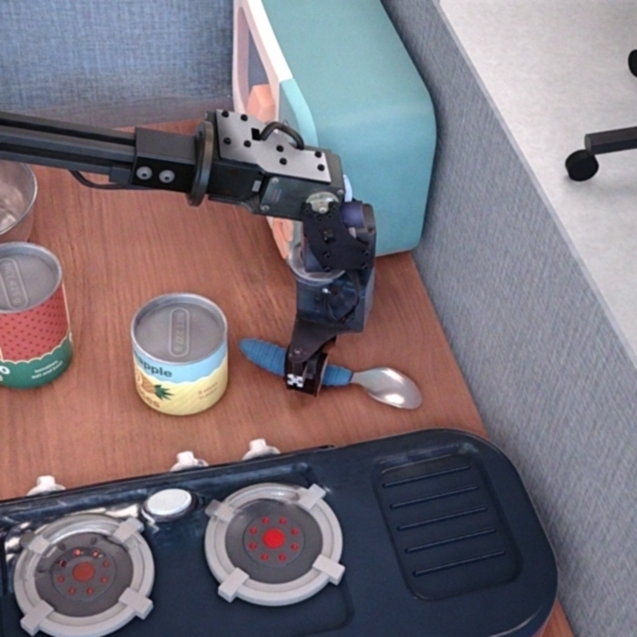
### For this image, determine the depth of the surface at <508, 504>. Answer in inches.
28.6 inches from the camera.

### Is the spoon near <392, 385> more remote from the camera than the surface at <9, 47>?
no

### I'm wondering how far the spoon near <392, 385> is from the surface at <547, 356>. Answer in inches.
Around 5.7 inches.

